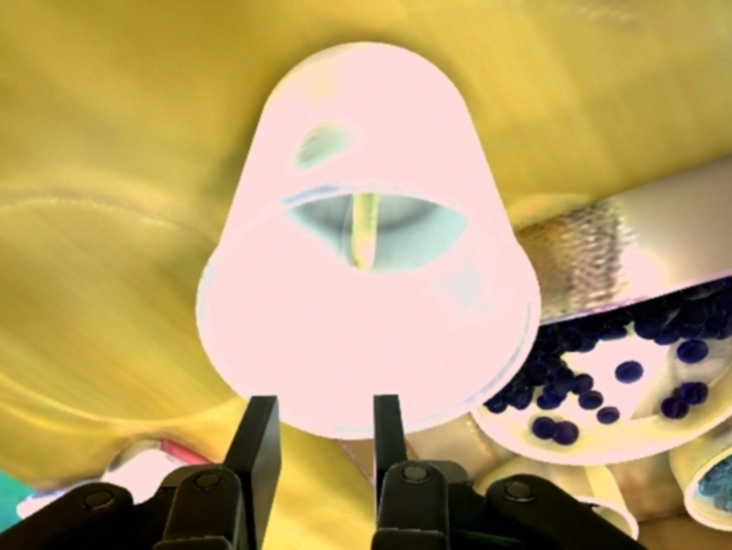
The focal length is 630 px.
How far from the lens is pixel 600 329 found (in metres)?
0.366

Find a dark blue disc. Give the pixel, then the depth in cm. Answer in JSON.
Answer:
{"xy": [687, 355], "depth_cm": 39.3}

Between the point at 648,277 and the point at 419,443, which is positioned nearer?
the point at 648,277

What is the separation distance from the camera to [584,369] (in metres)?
0.407

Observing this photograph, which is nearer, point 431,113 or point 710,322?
point 431,113

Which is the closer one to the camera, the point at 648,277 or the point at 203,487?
the point at 203,487

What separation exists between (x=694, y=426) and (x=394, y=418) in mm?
344

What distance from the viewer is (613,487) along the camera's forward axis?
0.453 meters

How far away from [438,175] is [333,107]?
2.21 inches

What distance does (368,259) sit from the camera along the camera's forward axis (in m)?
0.313

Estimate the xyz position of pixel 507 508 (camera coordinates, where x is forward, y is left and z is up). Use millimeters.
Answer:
(108, -24, -40)

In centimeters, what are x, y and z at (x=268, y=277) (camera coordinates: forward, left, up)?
(28.0, 4.4, -0.1)

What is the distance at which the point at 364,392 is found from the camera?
0.260 metres

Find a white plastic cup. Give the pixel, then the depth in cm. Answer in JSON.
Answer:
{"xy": [416, 341], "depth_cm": 27.6}

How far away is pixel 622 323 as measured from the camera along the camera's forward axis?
0.368 m

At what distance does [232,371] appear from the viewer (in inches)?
8.91

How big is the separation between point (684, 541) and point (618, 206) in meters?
0.317

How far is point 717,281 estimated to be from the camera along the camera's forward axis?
0.343 metres

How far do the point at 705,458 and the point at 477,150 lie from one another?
1.006ft
